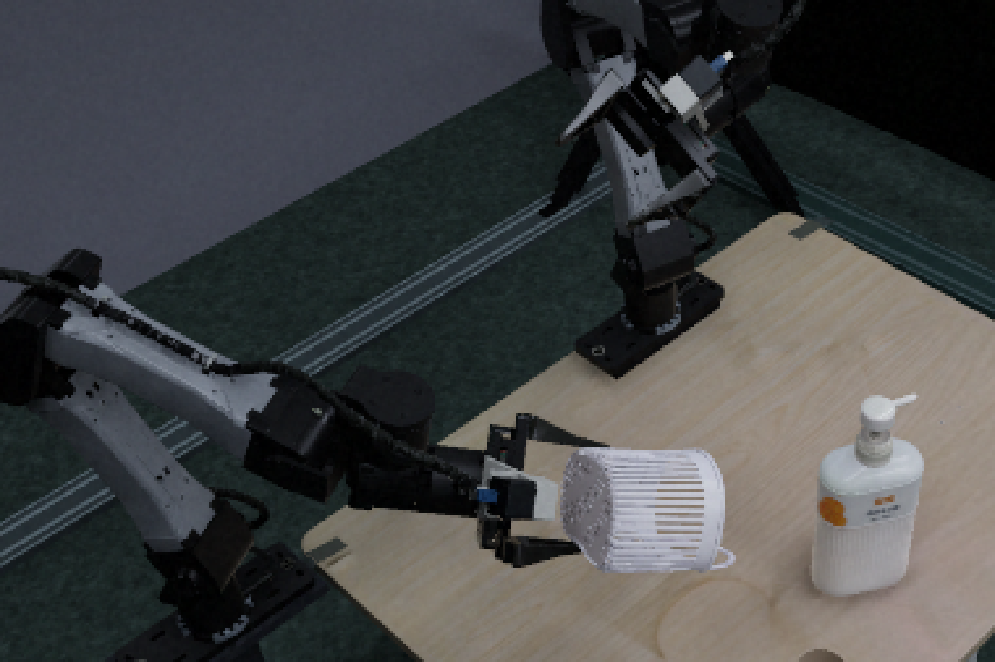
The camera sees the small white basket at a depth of 1.14 meters.
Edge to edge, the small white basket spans 0.10 meters.
